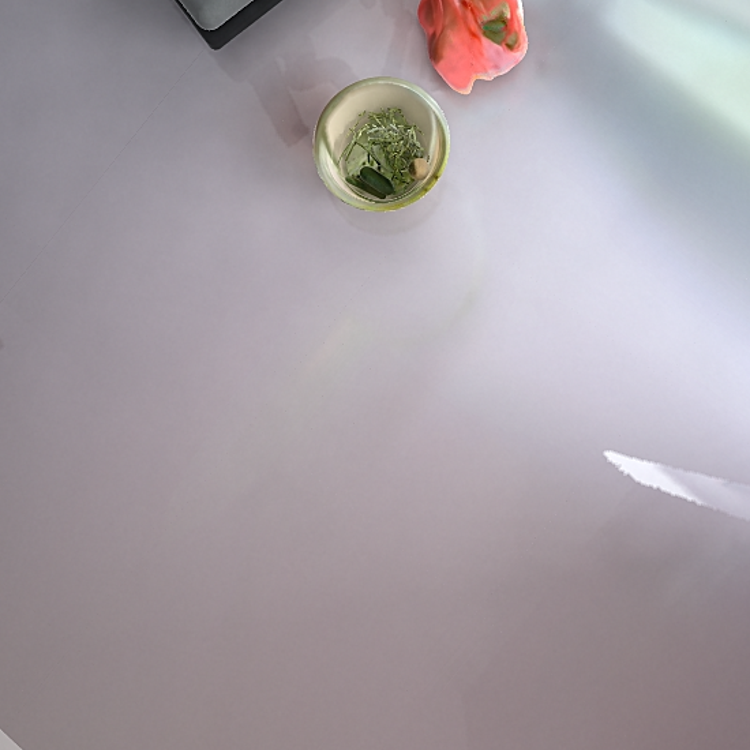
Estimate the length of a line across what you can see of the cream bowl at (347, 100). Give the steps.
Real span: about 36.0 cm
Edge pixels: (332, 192), (430, 95)
Span in pixels = sqrt((430 - 332)^2 + (192 - 95)^2) = 138 px
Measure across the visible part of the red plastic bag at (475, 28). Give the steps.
Real span: about 26.4 cm
Edge pixels: (427, 42), (523, 15)
Span in pixels = sqrt((523 - 427)^2 + (42 - 15)^2) = 100 px
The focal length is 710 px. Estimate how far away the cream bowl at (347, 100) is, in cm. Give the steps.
Distance from the camera = focal length * real span / span in pixels = 710 * 36.0 / 138 = 185.2 cm
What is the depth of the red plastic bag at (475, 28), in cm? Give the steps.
Distance from the camera = focal length * real span / span in pixels = 710 * 26.4 / 100 = 187.4 cm
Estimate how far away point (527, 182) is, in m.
1.954
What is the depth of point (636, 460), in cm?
188.7
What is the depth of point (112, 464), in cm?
200.2
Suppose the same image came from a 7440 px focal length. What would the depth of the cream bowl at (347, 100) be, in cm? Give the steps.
Distance from the camera = focal length * real span / span in pixels = 7440 * 36.0 / 138 = 1940.9 cm
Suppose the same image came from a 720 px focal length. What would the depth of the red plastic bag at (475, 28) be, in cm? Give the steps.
Distance from the camera = focal length * real span / span in pixels = 720 * 26.4 / 100 = 190.1 cm
